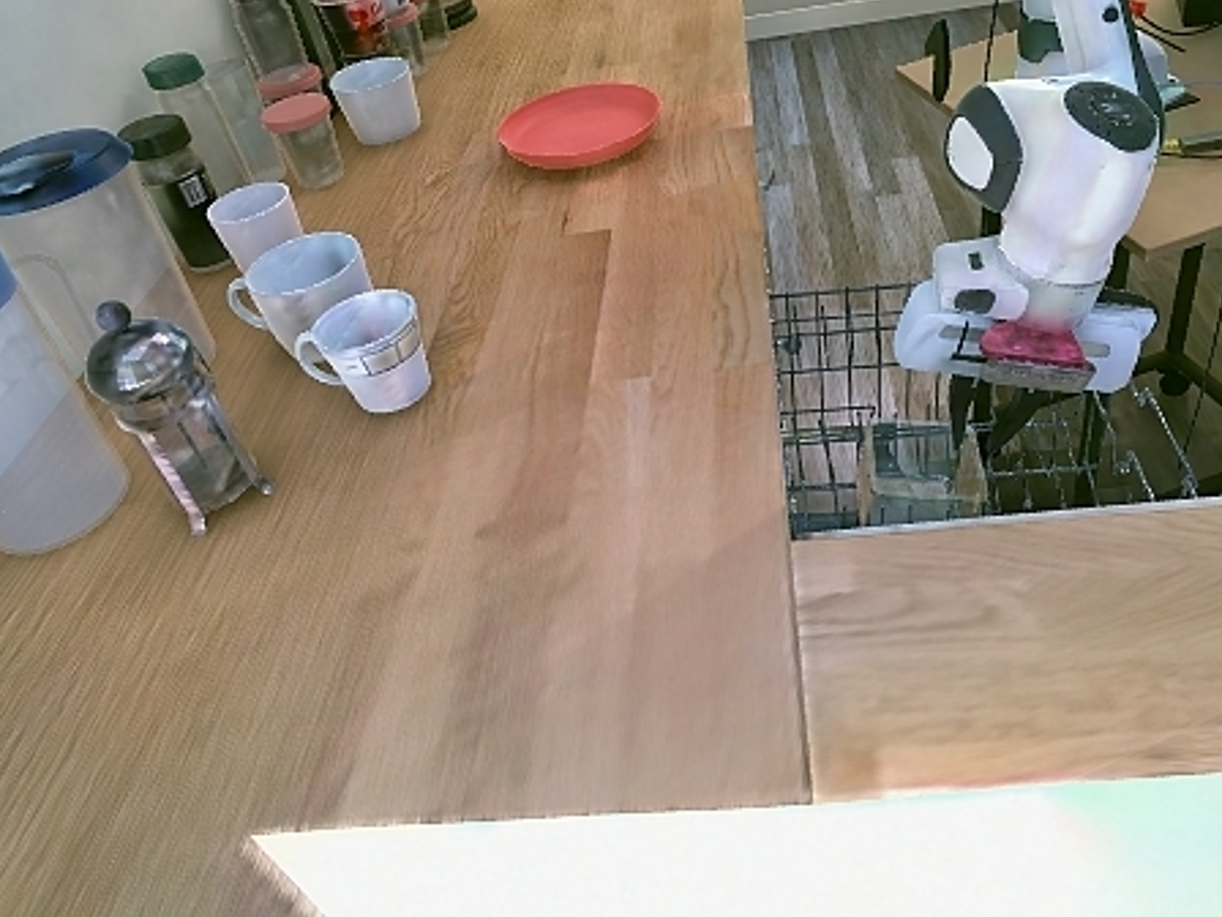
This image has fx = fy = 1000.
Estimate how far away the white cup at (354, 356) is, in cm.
85.1
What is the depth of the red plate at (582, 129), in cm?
119.0
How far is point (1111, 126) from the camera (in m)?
0.702
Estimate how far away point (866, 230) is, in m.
2.650
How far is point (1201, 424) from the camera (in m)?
1.907
